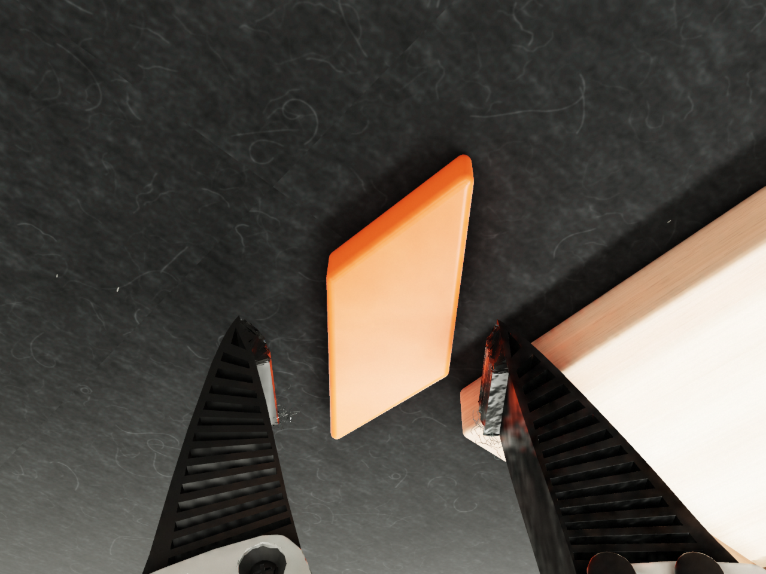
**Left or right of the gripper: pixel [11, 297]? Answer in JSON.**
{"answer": "left"}

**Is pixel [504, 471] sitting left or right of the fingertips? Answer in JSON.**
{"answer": "right"}

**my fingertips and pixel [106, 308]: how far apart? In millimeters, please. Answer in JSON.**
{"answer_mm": 60}

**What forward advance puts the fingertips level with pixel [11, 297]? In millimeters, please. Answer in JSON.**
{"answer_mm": 9}

